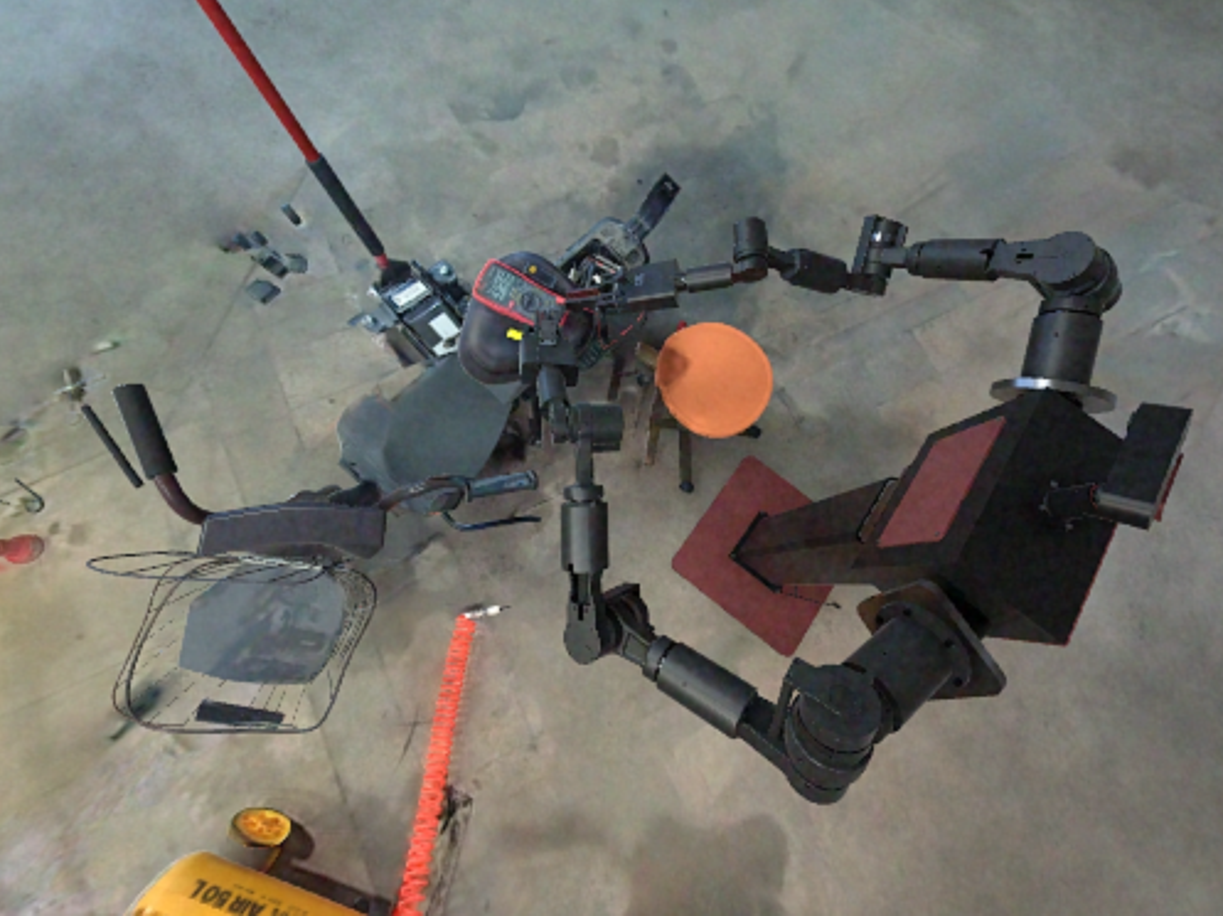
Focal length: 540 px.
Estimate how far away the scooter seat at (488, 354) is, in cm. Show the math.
Actual size ≈ 15.0 cm
Edge pixels: (486, 383), (493, 310)
Apparent size = sqrt((493 - 486)^2 + (383 - 310)^2) = 73 px
Depth = focal length * actual size / apparent size = 540 * 15.0 / 73 = 111.0 cm
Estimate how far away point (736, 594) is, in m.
1.693
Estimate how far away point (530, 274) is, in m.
1.100
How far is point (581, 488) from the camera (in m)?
0.771
